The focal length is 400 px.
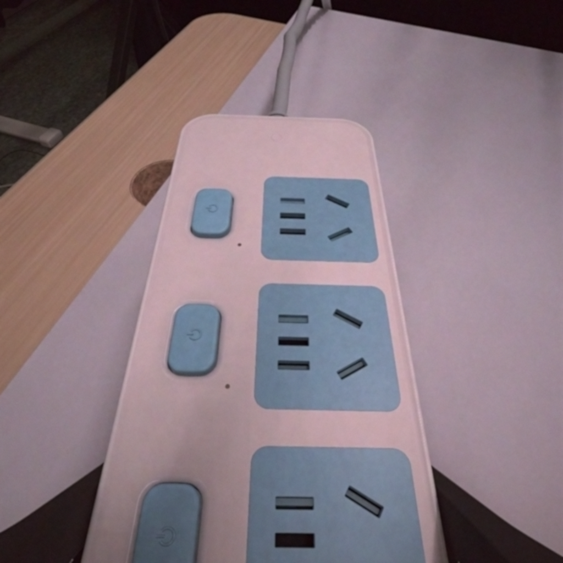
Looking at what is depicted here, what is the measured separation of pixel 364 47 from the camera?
335mm

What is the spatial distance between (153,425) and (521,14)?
1367 mm

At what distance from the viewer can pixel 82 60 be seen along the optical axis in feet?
5.036

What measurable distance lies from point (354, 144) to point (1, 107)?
5.365 ft

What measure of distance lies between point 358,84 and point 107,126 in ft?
0.617

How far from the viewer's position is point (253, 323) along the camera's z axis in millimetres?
102

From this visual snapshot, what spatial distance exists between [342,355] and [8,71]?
1.888 metres

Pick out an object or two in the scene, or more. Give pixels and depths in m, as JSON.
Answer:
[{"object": "grey power cord", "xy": [285, 66], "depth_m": 0.197}]

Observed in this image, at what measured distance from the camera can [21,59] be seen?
1524 mm

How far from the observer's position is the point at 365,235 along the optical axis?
11.9cm

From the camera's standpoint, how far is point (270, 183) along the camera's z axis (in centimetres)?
13.0

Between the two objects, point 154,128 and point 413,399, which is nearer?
point 413,399

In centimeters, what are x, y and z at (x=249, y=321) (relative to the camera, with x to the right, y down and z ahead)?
(-0.8, 1.0, 10.3)

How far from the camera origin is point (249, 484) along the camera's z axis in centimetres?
8.2

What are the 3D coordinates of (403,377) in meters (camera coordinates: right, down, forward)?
(0.029, 0.023, 0.096)

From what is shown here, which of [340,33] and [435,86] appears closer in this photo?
[435,86]

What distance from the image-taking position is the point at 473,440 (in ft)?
0.512

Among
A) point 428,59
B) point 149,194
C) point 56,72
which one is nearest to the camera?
point 149,194
